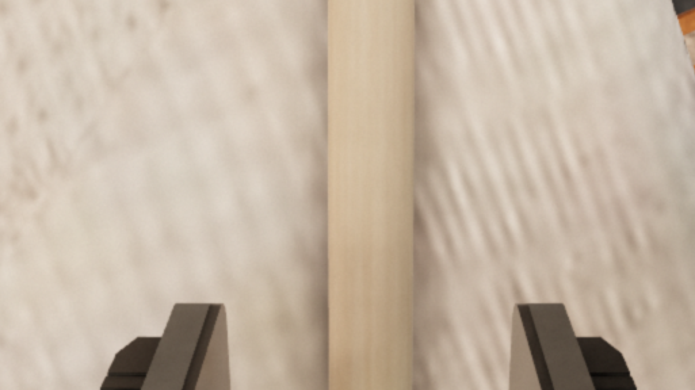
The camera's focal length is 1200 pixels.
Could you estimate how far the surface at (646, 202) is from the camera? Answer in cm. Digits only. 24.6
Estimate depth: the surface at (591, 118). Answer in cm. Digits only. 24.5
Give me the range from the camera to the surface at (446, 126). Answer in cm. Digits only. 24.6
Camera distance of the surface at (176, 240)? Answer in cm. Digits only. 24.9
